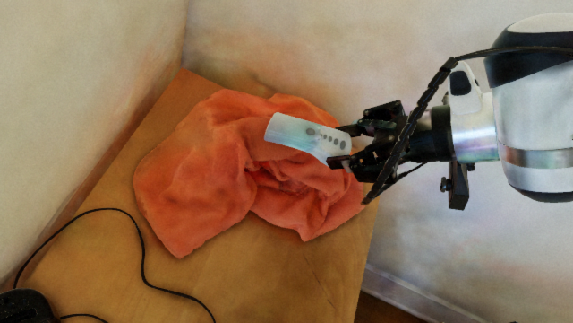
**Question:** How far is the white remote near x=278, y=131 from where the picture was taken in m?
**Answer:** 0.596

**Question:** What distance is point x=518, y=143 from the camera at in m?
**Answer:** 0.386

**Question:** Point x=494, y=279 from the white remote near x=278, y=131, distance in m?
**Answer:** 0.979

